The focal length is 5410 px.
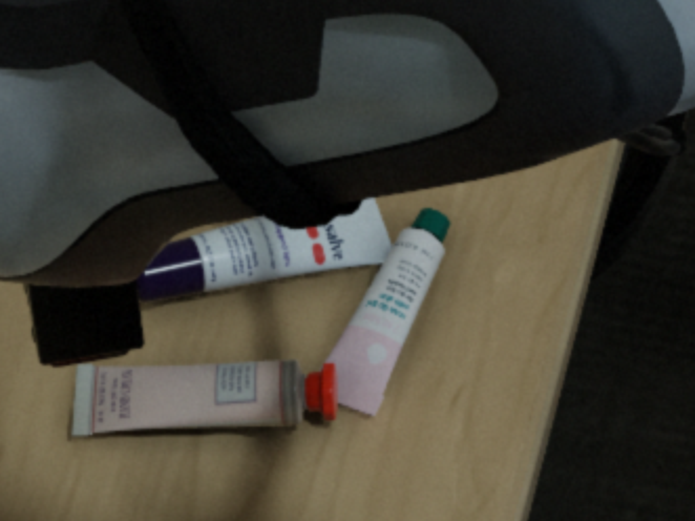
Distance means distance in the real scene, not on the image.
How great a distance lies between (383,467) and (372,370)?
0.03 meters

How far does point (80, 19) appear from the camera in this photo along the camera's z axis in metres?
1.08

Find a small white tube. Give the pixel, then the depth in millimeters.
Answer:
[391, 288], 1678 millimeters

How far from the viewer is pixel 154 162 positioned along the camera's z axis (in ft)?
3.60

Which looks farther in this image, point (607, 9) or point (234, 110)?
point (234, 110)

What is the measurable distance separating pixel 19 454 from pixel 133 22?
602 millimetres

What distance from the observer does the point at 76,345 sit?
1.37 metres

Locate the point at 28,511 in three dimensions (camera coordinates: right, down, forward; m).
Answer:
(-0.097, 0.076, 1.645)

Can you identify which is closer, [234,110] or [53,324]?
[234,110]

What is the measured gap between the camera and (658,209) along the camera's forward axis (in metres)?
2.64

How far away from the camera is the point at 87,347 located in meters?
1.37

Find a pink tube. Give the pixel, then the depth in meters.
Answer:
(129, 385), 1.661 meters

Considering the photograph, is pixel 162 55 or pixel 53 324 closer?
pixel 162 55

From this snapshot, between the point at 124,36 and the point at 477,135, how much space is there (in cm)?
8.4

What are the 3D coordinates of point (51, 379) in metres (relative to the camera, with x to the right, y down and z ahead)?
(-0.091, 0.037, 1.672)

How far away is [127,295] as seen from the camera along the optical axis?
1.36 meters

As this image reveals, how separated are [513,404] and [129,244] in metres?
0.55

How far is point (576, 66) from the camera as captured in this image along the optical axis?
3.284ft

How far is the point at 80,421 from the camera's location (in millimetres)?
1656
